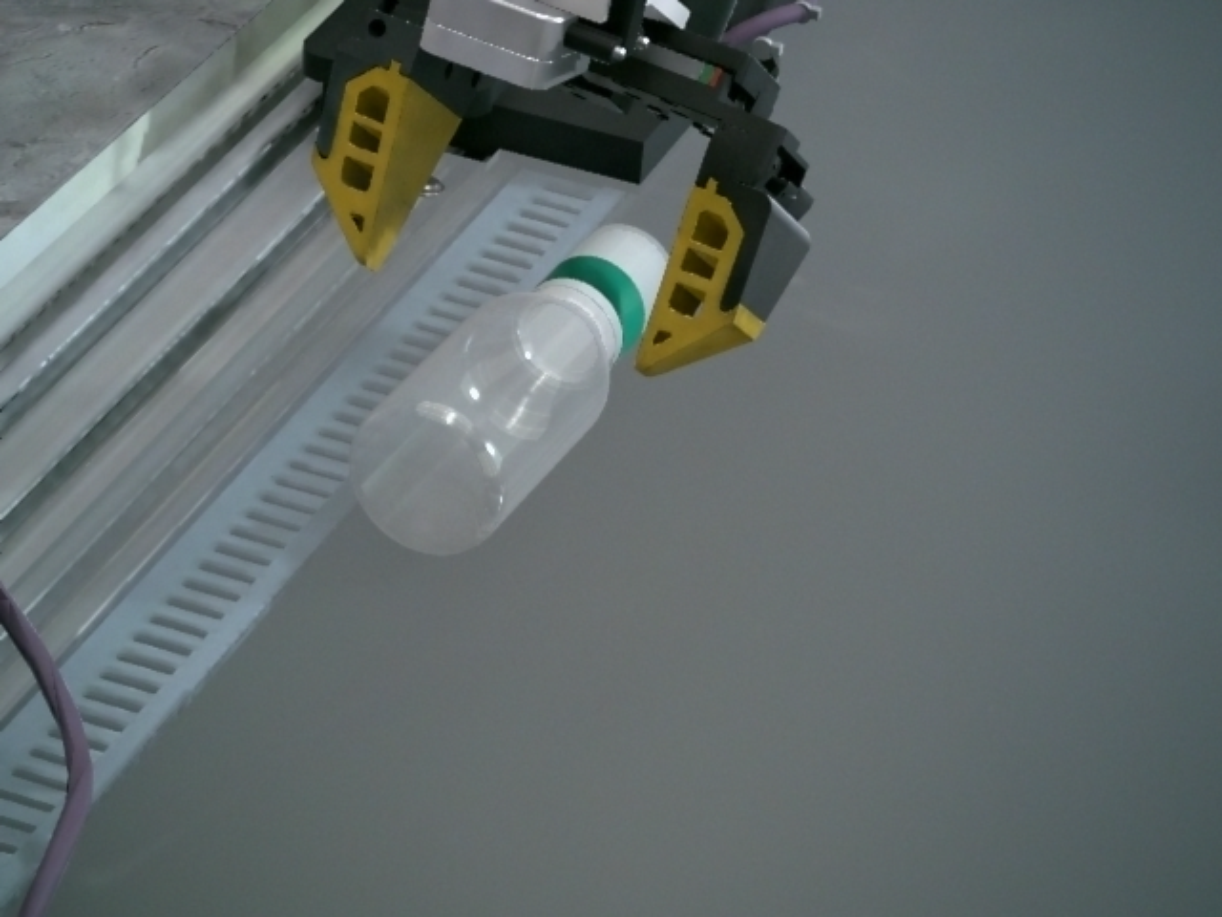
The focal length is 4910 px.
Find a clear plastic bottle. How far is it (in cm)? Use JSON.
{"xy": [480, 411], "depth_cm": 145.0}
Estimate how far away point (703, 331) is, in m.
1.491
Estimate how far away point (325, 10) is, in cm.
182.6
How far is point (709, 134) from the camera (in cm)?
153.4
